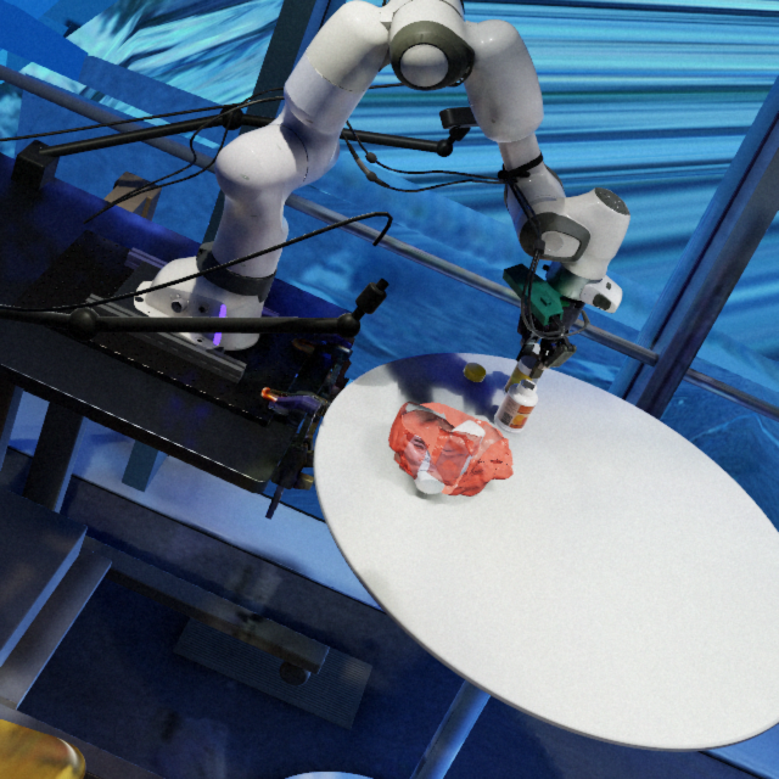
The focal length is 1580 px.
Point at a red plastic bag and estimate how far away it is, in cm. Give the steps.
Location: (435, 430)
Opposite edges: (391, 427), (511, 476)
Span in the image = √((511 − 391)² + (476 − 427)²) = 130 px
True span ≈ 21.7 cm
Depth = focal length × true span ÷ span in the image = 1580 × 21.7 ÷ 130 = 263.7 cm
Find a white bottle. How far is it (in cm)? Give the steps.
Location: (515, 408)
Opposite edges: (504, 430), (531, 381)
Span in the image = √((531 − 504)² + (430 − 381)²) = 56 px
True span ≈ 10.0 cm
Depth = focal length × true span ÷ span in the image = 1580 × 10.0 ÷ 56 = 282.1 cm
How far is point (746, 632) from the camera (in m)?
2.591
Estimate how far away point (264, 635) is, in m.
3.547
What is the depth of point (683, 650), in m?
2.495
